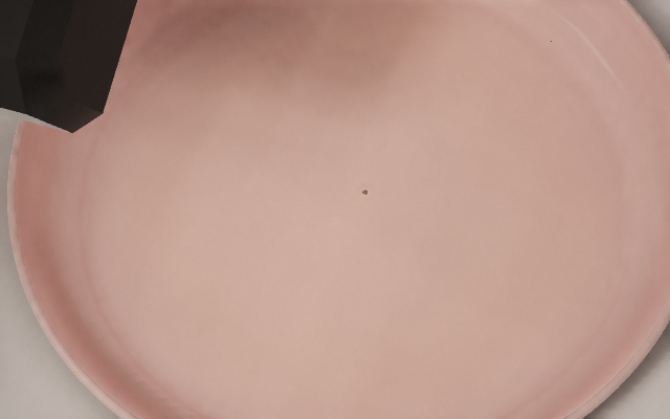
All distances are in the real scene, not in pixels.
The distance from pixel (52, 418) to pixel (331, 182) is 10.8 centimeters.
The distance from pixel (171, 394) to pixel (610, 56) is 17.0 centimeters.
The camera sees pixel (610, 56) at a depth of 52.6 centimeters.
Relative to the camera, pixel (285, 74) sits at a depth of 53.7 centimeters.
The real-world distance between pixel (551, 80) and pixel (285, 74) is approximately 8.3 centimeters.
The distance from the camera to pixel (641, 28) comes out to 51.5 centimeters.
